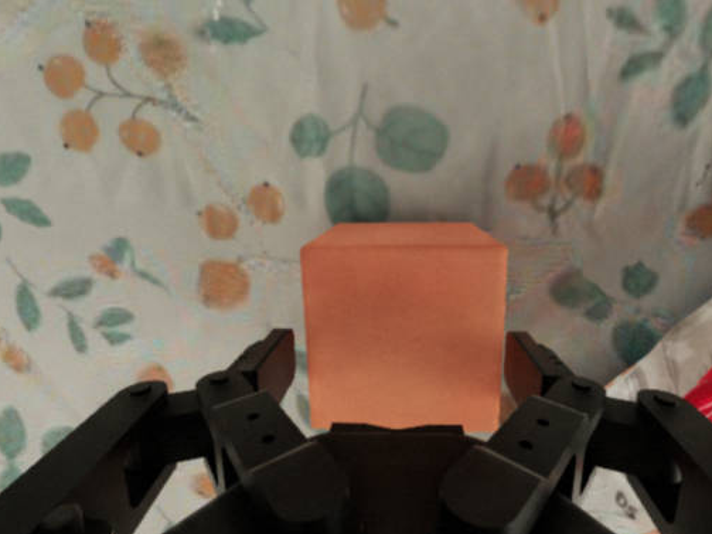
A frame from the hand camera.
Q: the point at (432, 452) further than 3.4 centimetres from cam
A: Yes
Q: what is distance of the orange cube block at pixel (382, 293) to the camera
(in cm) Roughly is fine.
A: 12
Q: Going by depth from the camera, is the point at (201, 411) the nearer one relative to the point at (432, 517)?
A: No
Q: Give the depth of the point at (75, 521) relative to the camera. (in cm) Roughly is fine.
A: 7
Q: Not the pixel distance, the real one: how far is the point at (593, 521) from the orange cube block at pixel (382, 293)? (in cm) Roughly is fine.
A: 8
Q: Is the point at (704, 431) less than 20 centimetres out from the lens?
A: Yes
